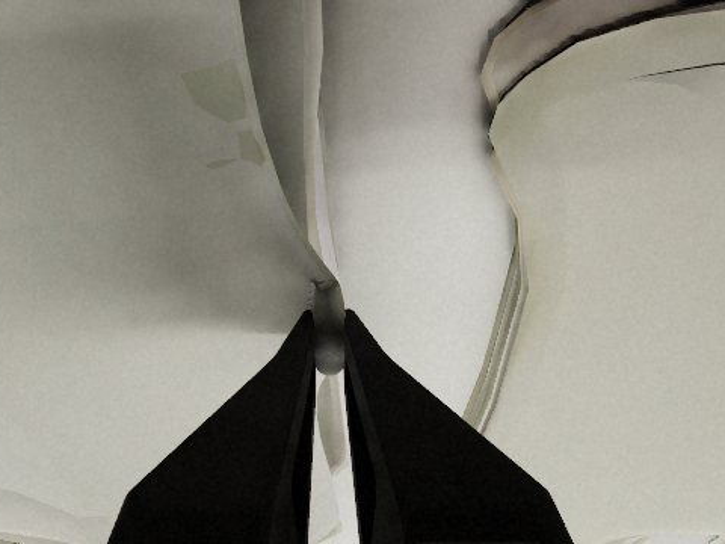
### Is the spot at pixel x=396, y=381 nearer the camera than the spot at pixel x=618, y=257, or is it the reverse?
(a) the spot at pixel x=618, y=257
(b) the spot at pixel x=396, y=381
(b)

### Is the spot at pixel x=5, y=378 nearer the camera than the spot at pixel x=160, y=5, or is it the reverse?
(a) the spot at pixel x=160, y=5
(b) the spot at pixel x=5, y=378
(a)

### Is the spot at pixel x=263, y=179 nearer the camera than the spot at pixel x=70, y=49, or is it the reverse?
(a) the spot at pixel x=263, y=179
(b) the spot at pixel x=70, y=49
(b)

